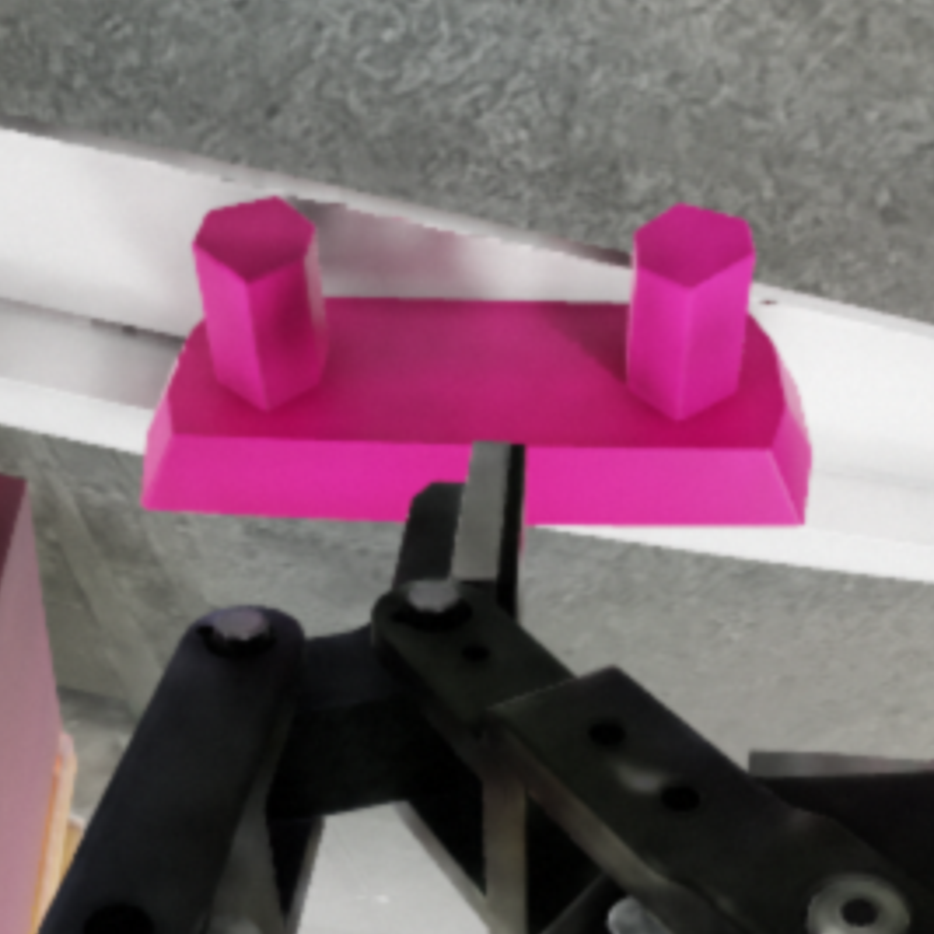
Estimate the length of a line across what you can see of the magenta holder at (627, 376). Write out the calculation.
Physical size ~ 14.0 cm
Opposite edges: (179, 357), (786, 368)
Apparent size = sqrt((786 - 179)**2 + (368 - 357)**2) = 607 px
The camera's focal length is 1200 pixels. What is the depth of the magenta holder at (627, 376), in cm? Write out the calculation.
Depth = focal length * physical size / apparent size = 1200 * 14.0 / 607 = 27.7 cm
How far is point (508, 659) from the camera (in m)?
0.11
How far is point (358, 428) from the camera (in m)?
0.25
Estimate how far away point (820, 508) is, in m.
0.34
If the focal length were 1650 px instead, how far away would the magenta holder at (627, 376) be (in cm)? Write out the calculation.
Depth = focal length * physical size / apparent size = 1650 * 14.0 / 607 = 38.1 cm
